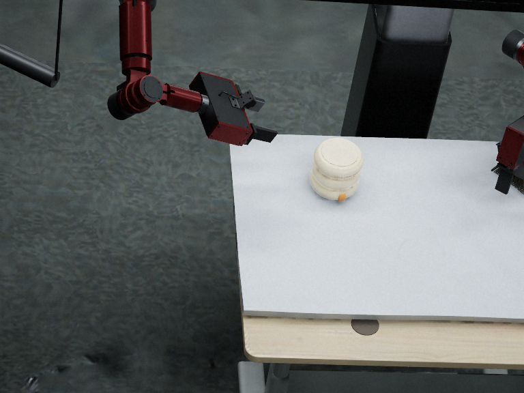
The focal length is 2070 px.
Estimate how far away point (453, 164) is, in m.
4.434
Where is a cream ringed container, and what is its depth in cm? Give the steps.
Pixel: (333, 183)
Opposite edges: (330, 199), (342, 138)
Size in the image = √((342 - 330)² + (199 - 138)²) = 62 px
Physical size ≈ 12.9 cm
Depth = focal length · physical size / size in the image = 2070 · 12.9 / 62 = 430.7 cm
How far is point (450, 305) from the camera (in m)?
4.159
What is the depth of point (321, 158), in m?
4.260
